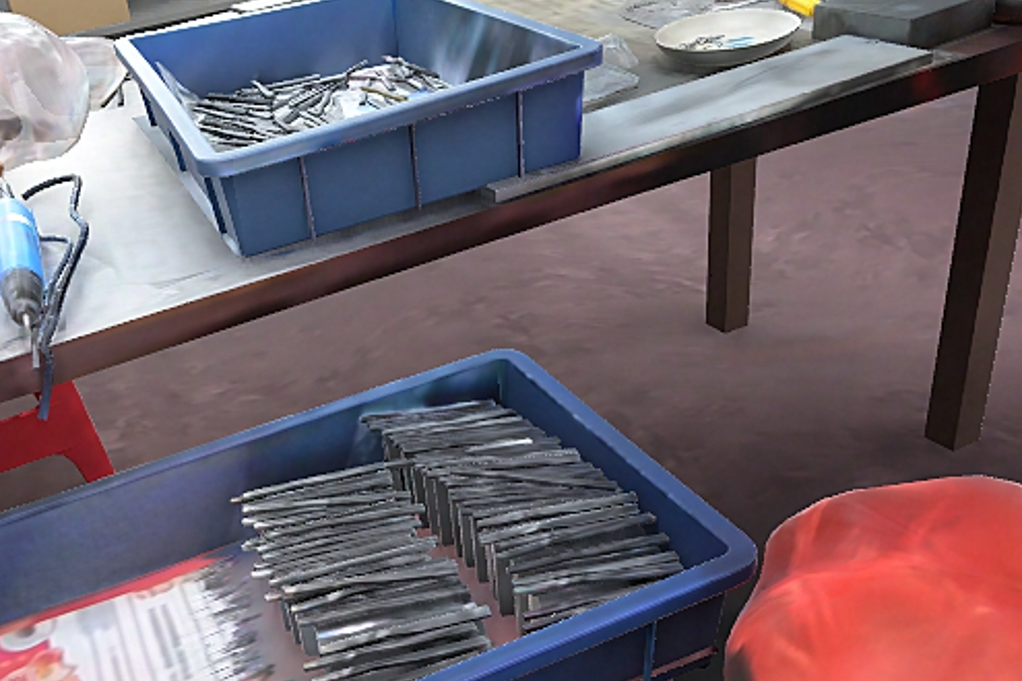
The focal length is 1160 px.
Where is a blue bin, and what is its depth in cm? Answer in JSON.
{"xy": [407, 159], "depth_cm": 77.8}
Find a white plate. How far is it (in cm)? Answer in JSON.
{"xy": [769, 29], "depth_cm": 103.1}
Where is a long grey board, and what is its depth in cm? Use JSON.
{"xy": [636, 133], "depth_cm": 85.4}
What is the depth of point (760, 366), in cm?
181.6
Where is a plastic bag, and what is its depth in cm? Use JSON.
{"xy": [34, 114], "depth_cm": 101.2}
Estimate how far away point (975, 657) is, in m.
0.474
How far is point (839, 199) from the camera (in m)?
2.310
